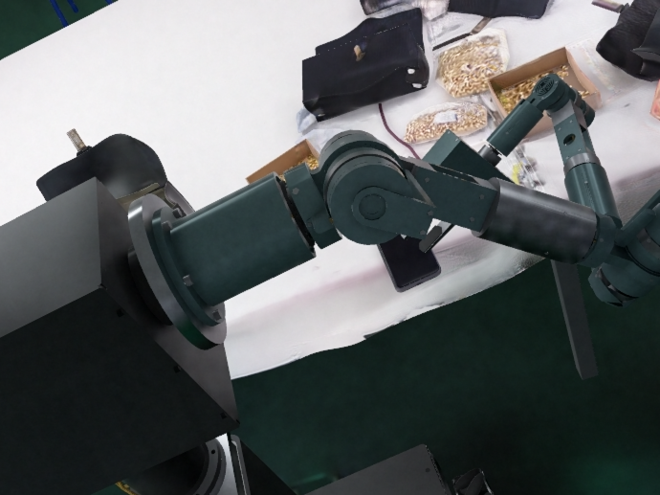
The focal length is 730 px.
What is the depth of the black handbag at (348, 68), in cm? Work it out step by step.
Physical size ≈ 27.4 cm
Edge pixels: (302, 83), (423, 45)
Apparent size = sqrt((423 - 302)^2 + (83 - 45)^2) = 127 px
Distance from the camera = focal length * physical size / apparent size = 730 * 27.4 / 127 = 157.5 cm
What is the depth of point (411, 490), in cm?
148.4
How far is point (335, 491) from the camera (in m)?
1.551
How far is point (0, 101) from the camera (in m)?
2.266
